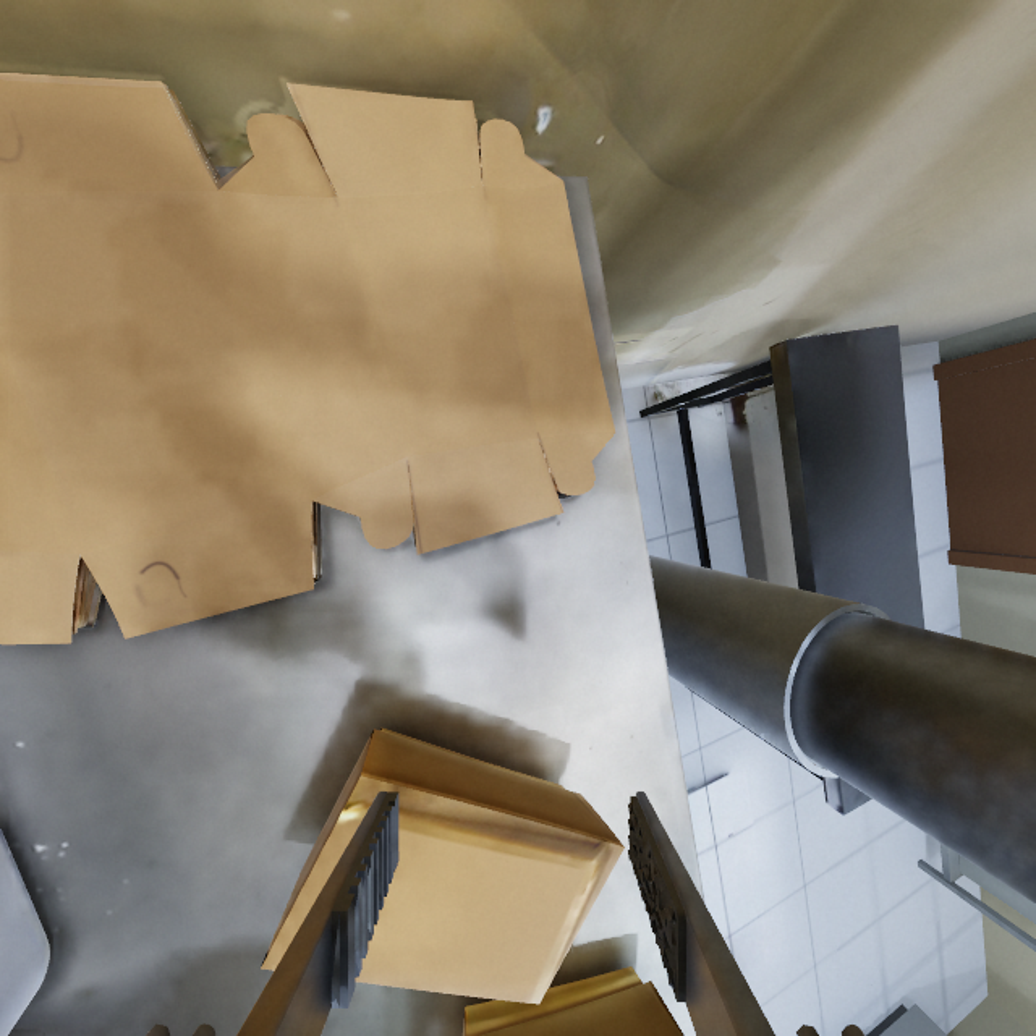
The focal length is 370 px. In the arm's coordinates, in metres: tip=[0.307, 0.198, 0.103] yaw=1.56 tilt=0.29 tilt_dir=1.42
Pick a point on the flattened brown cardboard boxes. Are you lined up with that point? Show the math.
Flattened brown cardboard boxes: pixel (251, 374)
Where the gripper would land: (467, 682)
Gap right in the image: about -0.102 m
Gap up in the image: about 0.172 m
Image right, in the arm's axes = (cos(yaw), sin(yaw)) = (cos(1.56), sin(1.56)) = (0.011, 1.000)
Image up, in the arm's axes = (-sin(yaw), cos(yaw)) = (-1.000, 0.011)
Move = gap right * image right + gap up * image up = -0.102 * (0.011, 1.000) + 0.172 * (-1.000, 0.011) = (-0.173, -0.100) m
Target = tip + move = (0.307, 0.198) + (-0.173, -0.100) = (0.134, 0.098) m
Length of the move = sqrt((-0.173)^2 + (-0.100)^2) = 0.200 m
Lined up (within 0.02 m)? 0.200 >= 0.02, so no
